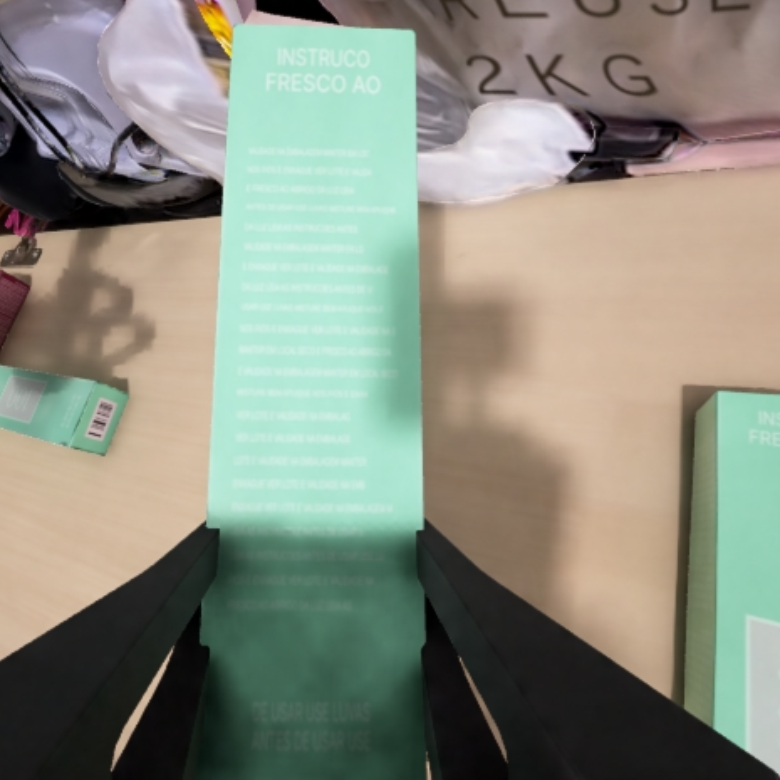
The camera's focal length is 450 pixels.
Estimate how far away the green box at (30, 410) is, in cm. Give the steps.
Physical size: about 4.7 cm
Edge pixels: (24, 434), (42, 372)
Size in pixels = sqrt((42 - 24)^2 + (434 - 372)^2) = 65 px
Distance from the camera = focal length * physical size / size in pixels = 450 * 4.7 / 65 = 32.5 cm
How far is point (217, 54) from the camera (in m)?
0.242
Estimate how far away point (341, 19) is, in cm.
26.6
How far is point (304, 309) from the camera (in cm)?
10.4
